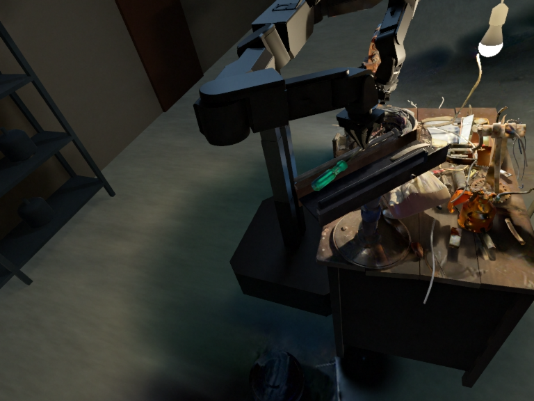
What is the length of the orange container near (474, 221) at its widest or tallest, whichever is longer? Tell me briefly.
12.8 cm end to end.
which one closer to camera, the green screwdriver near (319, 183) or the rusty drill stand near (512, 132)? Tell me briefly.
Should be the green screwdriver.
